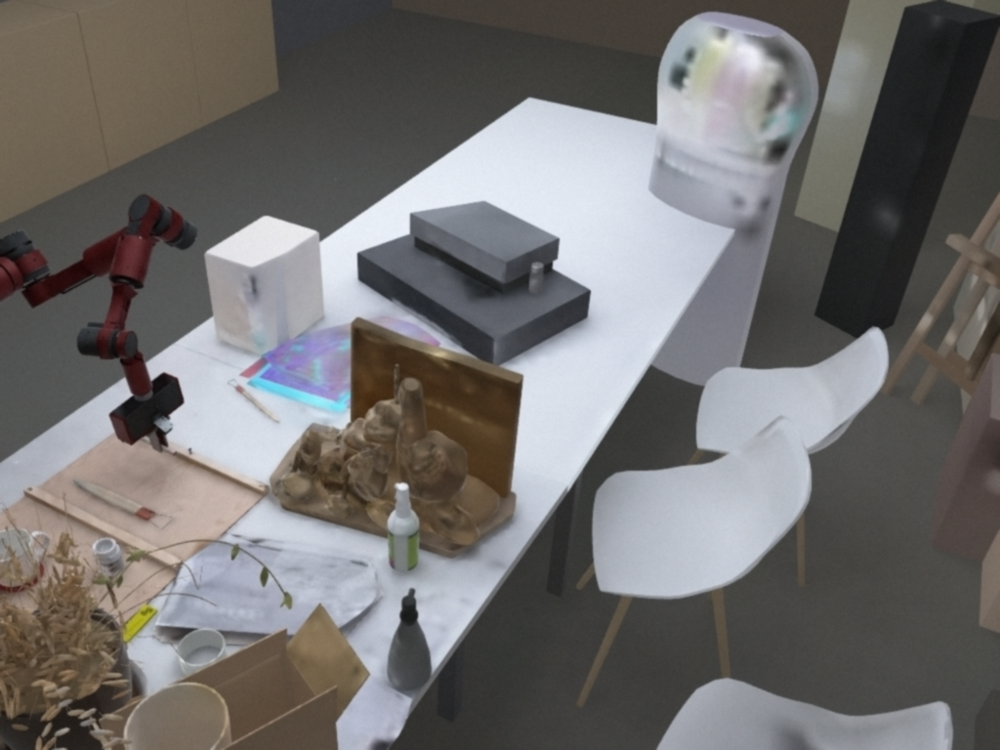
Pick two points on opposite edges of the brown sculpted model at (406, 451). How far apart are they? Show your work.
Actual span ≈ 42.9 cm
Opposite edges: (377, 536), (443, 348)
Apparent span = √((443 − 377)² + (536 − 348)²) = 199 px
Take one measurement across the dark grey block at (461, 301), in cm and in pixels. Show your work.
Actual span ≈ 67.7 cm
Opposite edges: (357, 276), (567, 328)
Apparent span = √((567 − 357)² + (328 − 276)²) = 216 px
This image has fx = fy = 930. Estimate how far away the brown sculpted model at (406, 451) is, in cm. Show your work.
Distance = focal length × actual span / apparent span = 930 × 42.9 / 199 = 200.5 cm
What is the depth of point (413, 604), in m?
1.623
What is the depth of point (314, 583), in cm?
188.5
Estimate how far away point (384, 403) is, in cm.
199.9
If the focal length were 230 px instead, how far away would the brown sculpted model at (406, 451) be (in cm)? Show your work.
Distance = focal length × actual span / apparent span = 230 × 42.9 / 199 = 49.6 cm
